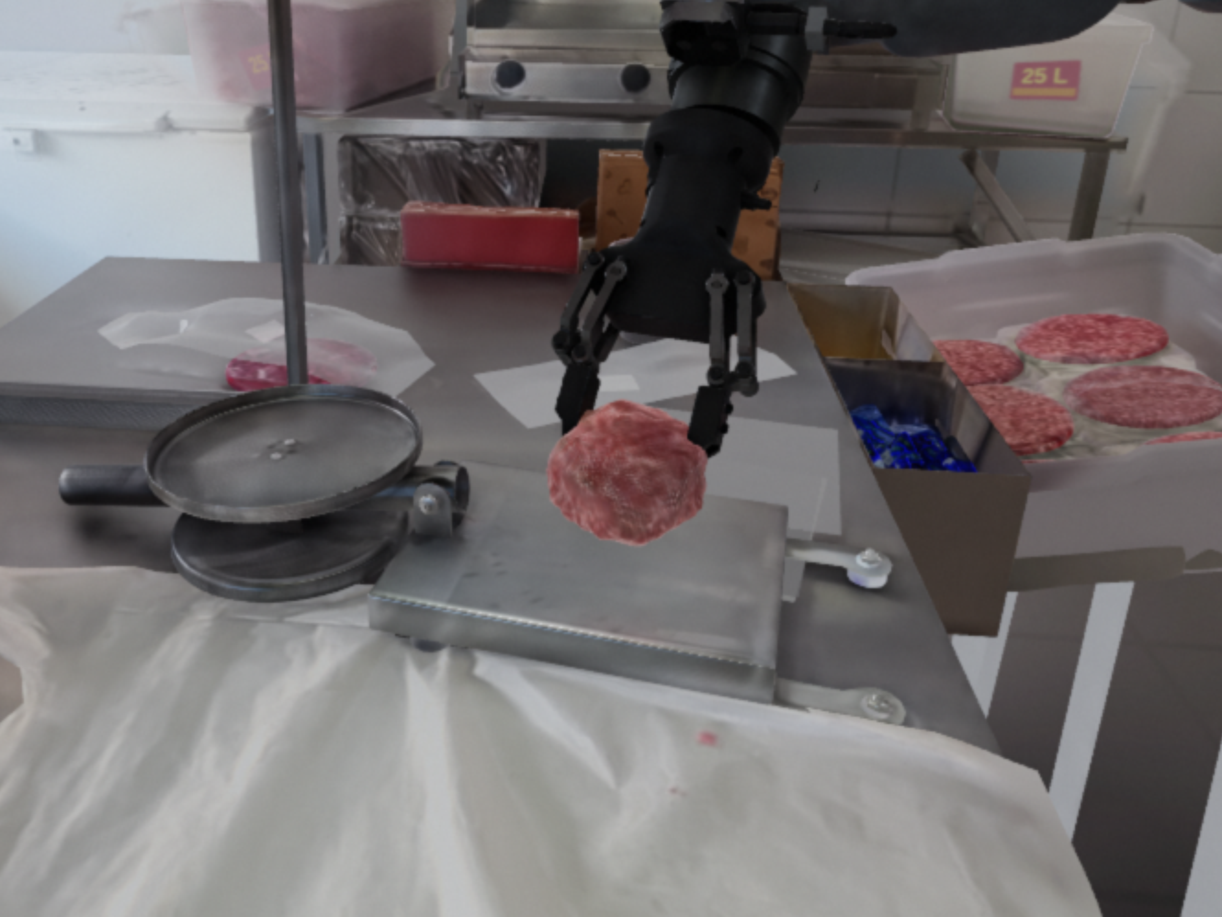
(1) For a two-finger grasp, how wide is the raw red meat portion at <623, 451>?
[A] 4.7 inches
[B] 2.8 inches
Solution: B
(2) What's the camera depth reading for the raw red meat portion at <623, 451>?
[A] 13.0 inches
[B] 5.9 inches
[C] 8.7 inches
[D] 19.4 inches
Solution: D
